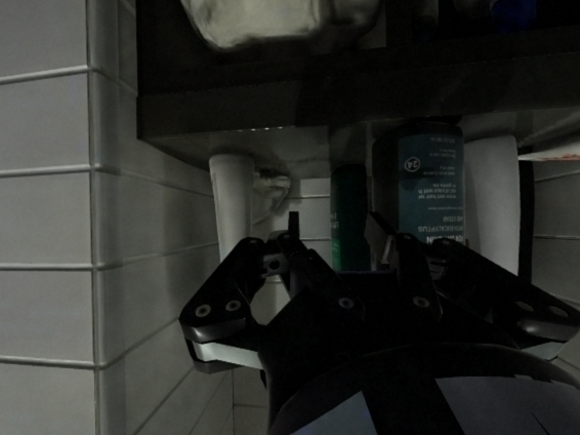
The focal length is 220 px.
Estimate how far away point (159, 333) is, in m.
0.22
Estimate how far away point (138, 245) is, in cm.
19.9
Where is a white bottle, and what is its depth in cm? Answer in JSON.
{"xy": [232, 208], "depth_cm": 21.8}
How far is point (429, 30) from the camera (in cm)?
28.6
